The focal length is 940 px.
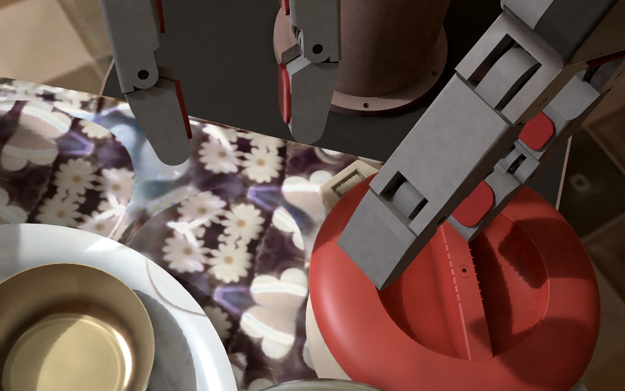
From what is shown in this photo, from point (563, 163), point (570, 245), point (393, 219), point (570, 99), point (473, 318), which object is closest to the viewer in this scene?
point (393, 219)

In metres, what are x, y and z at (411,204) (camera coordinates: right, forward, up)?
(0.048, 0.459, -0.005)

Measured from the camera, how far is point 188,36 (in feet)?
3.336

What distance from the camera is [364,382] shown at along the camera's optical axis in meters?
0.562

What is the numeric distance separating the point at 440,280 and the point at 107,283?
0.735 feet

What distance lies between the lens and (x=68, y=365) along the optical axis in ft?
2.099

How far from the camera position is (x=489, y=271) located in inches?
24.42

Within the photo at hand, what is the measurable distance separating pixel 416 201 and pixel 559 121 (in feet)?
0.358

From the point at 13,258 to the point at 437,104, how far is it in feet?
1.159

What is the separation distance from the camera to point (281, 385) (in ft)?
1.758

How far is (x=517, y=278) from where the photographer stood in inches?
24.23

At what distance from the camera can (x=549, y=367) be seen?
570 millimetres

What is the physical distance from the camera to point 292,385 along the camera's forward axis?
1.762 ft

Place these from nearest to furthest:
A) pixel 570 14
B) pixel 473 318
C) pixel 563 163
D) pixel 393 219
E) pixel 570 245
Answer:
pixel 570 14 < pixel 393 219 < pixel 473 318 < pixel 570 245 < pixel 563 163

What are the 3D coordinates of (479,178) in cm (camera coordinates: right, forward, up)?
(8.0, 44.9, 0.8)

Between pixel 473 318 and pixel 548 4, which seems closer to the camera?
pixel 548 4

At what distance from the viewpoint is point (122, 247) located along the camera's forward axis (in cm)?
65.6

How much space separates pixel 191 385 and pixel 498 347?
204 millimetres

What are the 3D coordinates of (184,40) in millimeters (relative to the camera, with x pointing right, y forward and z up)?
(-138, 1014, 166)

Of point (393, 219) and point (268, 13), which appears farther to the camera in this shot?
point (268, 13)

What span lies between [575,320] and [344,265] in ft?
0.485

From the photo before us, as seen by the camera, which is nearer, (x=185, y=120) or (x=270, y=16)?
(x=185, y=120)

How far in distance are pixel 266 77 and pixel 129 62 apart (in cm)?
50.7
